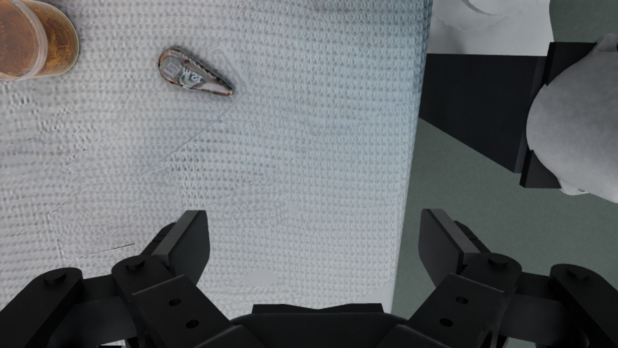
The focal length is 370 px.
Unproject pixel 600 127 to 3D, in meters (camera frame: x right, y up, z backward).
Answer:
(0.274, 0.044, -0.346)

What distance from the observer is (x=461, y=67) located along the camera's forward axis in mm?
625

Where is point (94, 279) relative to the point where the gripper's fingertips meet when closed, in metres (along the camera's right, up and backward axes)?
(-0.063, -0.009, 0.049)

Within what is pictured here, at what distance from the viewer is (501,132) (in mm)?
493

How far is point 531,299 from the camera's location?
9.7 centimetres

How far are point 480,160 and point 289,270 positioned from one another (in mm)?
881

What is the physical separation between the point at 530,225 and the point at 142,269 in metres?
1.384

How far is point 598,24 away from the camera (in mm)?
1033

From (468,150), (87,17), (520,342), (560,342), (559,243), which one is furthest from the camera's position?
(520,342)

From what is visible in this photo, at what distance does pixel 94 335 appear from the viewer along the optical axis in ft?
0.323

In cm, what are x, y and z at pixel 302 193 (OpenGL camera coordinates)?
(-0.8, -2.4, -46.7)

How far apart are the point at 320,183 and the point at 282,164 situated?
54 mm

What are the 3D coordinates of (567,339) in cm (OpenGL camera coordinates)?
(6.7, -4.3, -9.6)

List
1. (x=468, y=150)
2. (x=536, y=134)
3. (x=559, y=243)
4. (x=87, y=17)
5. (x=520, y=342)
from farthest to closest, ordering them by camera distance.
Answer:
(x=520, y=342)
(x=559, y=243)
(x=468, y=150)
(x=536, y=134)
(x=87, y=17)

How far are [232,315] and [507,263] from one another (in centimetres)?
48.9

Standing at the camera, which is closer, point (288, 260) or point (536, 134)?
point (536, 134)

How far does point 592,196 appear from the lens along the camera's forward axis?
119.8 centimetres

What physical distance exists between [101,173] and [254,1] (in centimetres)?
27.9

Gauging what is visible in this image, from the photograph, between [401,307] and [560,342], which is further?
[401,307]

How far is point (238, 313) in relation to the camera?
525 mm

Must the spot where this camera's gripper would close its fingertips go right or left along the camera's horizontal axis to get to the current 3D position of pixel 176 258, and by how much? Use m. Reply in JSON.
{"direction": "left", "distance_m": 0.043}

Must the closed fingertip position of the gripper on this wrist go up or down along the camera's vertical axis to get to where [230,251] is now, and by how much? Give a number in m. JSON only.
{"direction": "down", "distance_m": 0.082}

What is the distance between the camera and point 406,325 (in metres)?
0.072

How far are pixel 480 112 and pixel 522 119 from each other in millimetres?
109

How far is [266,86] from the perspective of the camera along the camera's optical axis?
1.395 feet

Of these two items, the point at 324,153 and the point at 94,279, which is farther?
the point at 324,153

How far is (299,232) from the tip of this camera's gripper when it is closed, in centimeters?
33.5
